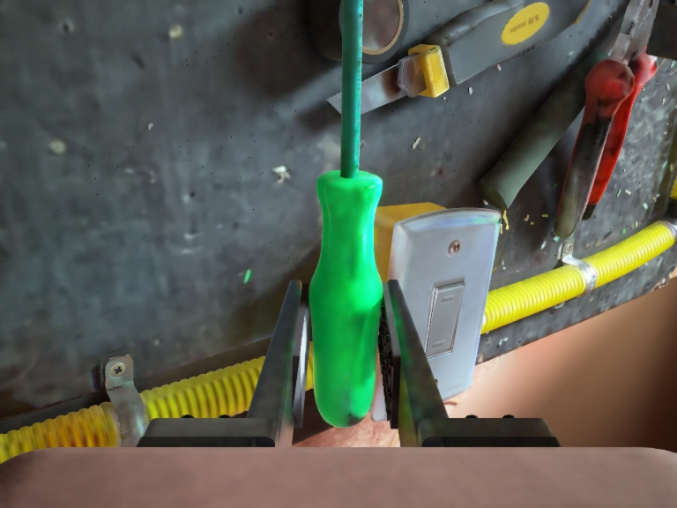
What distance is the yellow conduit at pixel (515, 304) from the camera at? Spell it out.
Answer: Three hundred ninety-six millimetres
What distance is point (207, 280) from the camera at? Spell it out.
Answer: Two hundred eighty-five millimetres
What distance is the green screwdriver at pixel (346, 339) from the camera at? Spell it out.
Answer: One hundred ninety-three millimetres
